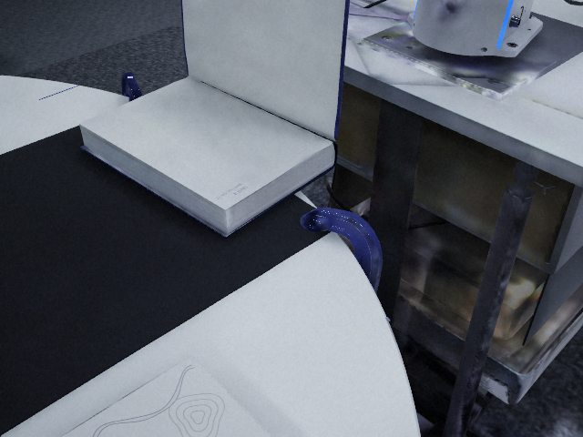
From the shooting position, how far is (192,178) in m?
0.708

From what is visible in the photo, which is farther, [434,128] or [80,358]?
[434,128]

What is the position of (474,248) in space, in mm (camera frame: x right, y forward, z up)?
(373, 1346, -62)

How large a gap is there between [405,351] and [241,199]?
32.30 inches

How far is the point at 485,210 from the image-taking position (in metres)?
1.099

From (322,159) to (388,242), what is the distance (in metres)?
0.407

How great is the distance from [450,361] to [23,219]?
35.34 inches

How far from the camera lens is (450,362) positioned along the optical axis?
1309mm

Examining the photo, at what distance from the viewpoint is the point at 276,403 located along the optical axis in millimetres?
529

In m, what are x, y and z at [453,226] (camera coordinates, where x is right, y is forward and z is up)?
(0.344, 1.403, -0.016)

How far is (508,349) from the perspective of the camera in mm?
1274

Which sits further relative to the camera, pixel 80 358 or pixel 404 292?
pixel 404 292

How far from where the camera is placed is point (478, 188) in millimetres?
1088

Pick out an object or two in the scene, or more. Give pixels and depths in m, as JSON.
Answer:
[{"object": "blue clamp", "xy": [348, 222], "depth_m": 0.680}, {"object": "open book", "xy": [248, 66], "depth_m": 0.811}]

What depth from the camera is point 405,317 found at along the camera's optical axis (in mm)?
1340

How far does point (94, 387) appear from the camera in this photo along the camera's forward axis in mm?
537

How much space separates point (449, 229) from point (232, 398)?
98.9 cm

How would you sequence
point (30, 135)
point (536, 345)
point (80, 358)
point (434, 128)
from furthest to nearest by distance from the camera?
point (536, 345) → point (434, 128) → point (30, 135) → point (80, 358)
